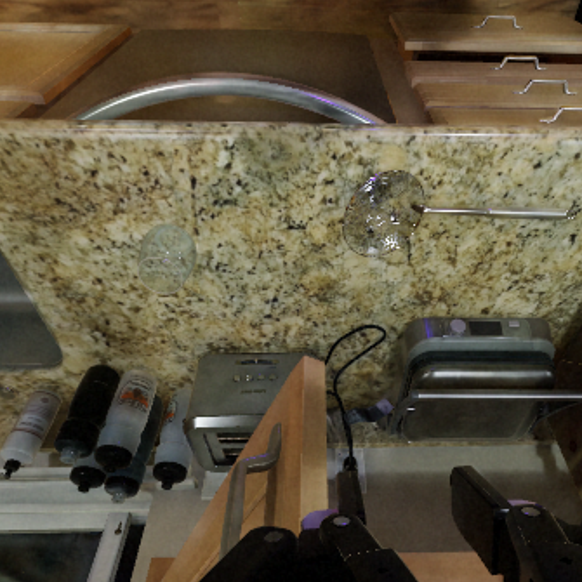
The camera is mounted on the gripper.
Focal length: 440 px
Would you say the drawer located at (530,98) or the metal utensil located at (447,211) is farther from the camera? That's the drawer.
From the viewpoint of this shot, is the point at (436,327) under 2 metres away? Yes
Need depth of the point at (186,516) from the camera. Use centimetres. 86.0 centimetres from the camera.
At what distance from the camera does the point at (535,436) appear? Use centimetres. The depth is 93.6 centimetres.
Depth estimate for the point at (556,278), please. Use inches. Approximately 31.4 inches.
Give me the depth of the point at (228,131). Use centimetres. 70.4 centimetres, roughly.
